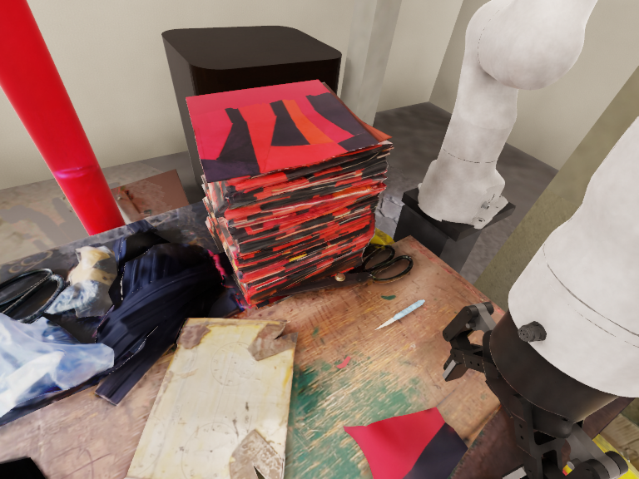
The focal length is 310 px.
What distance is the red patterned sheet at x=300, y=116 from the camera at in inches? Leave out the unit. 19.0
The stained cream card at x=239, y=381 — depth in inches? Leave out the unit. 16.4
i need the depth for the stacked patterned sheets at x=293, y=263
(in inches) Leave out the unit. 19.4
What distance separates point x=630, y=429 from the stained cream card at x=239, y=381 in inches? Leave out the unit. 53.6
If I drew a straight line from the stacked patterned sheets at x=293, y=263 to the red patterned sheet at x=300, y=116, how long would it be in inches? Leave out the unit. 9.0
